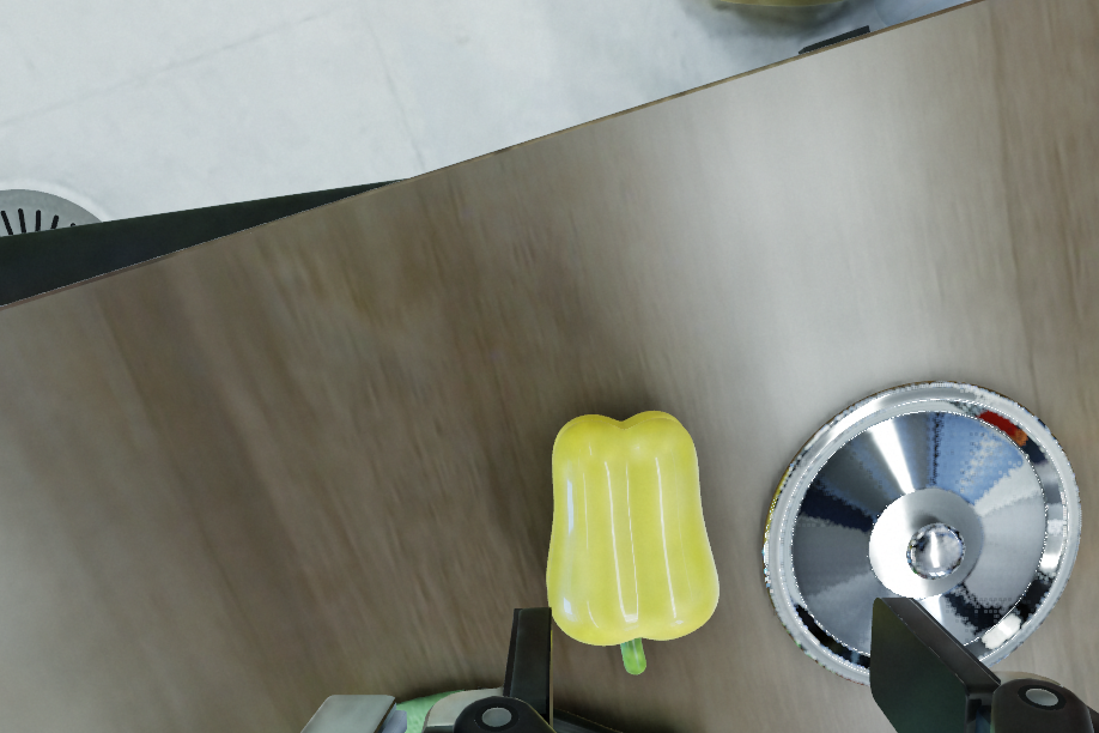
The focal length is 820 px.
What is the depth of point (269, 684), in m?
0.246
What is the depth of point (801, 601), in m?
0.250
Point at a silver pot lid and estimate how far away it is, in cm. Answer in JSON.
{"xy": [904, 470], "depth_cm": 24.1}
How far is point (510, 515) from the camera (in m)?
0.239
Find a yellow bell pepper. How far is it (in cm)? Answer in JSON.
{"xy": [625, 515], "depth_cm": 20.1}
